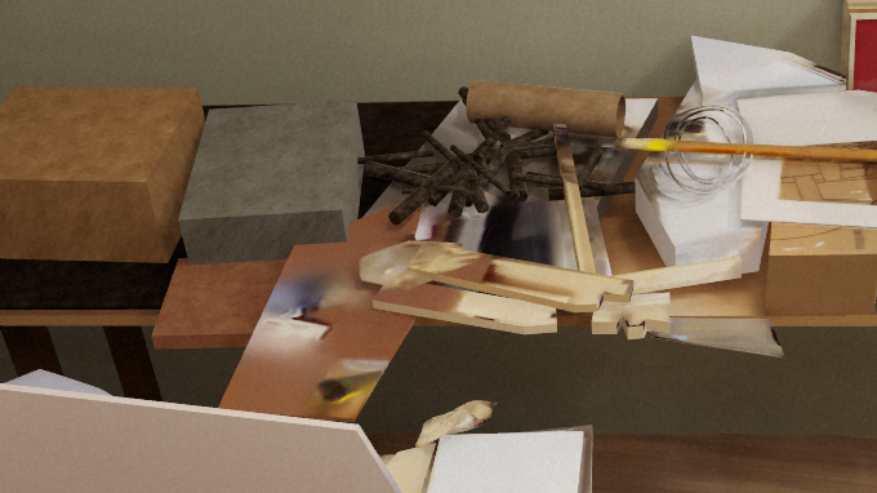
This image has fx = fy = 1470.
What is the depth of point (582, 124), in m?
2.23
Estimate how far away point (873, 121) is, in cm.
212.0
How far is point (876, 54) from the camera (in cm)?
219.6
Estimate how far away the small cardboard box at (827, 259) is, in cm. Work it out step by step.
True span ≈ 12.1 cm
Edges: (824, 316), (829, 226)
Span in the image = √((829 − 824)² + (316 − 226)²) = 90 px
Distance = focal length × true span / span in the image = 1470 × 12.1 / 90 = 197.6 cm
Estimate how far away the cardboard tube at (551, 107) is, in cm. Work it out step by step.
True span ≈ 24.6 cm
Edges: (467, 100), (625, 115)
Span in the image = √((625 − 467)² + (115 − 100)²) = 159 px
Distance = focal length × true span / span in the image = 1470 × 24.6 / 159 = 227.4 cm
